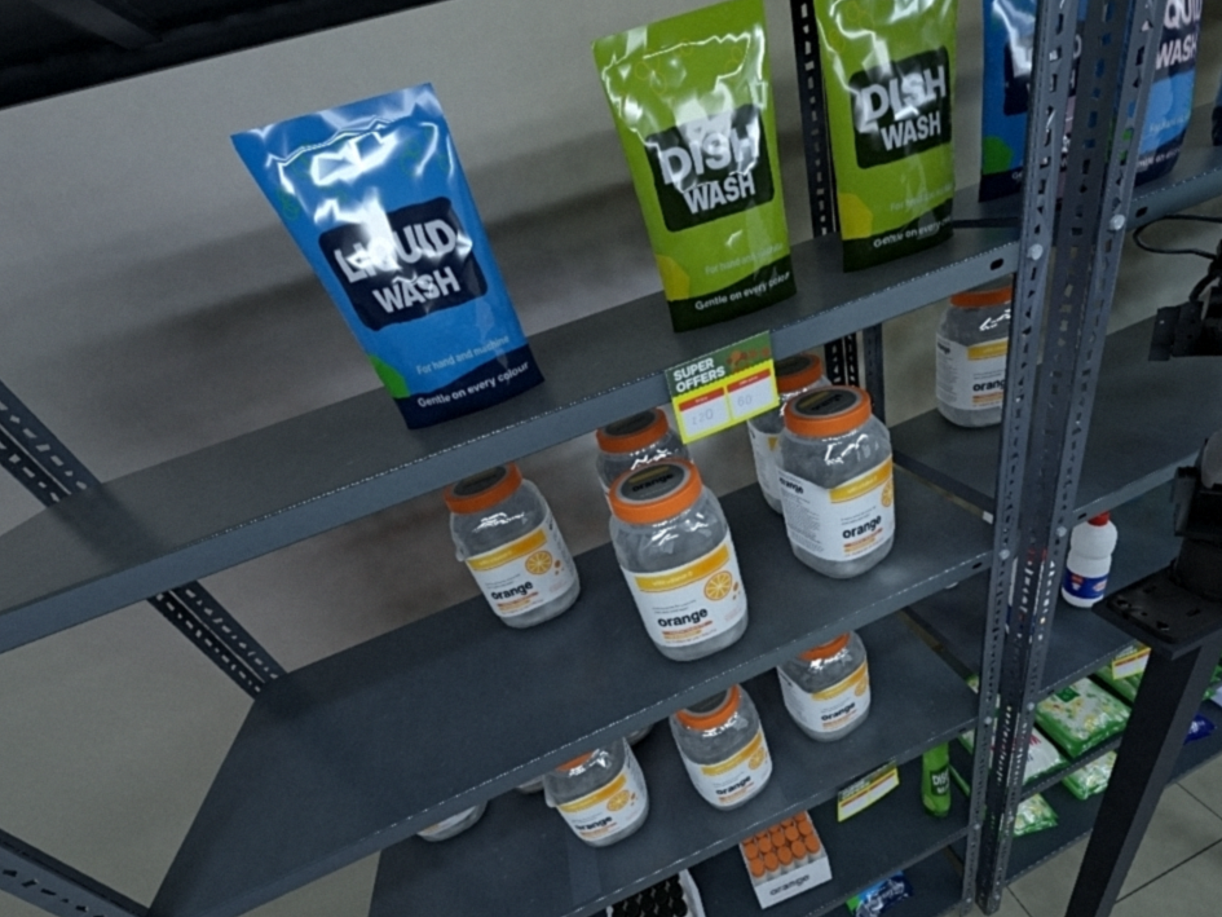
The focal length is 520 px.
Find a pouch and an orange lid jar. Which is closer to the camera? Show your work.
Pouch: pixel (873, 117), depth ≈ 48.2 cm
Orange lid jar: pixel (739, 772), depth ≈ 82.0 cm
Compare the depths: 48.2 < 82.0
Closer: pouch
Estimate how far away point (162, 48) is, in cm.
52.7
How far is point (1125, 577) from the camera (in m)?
1.05
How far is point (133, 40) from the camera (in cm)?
50.0
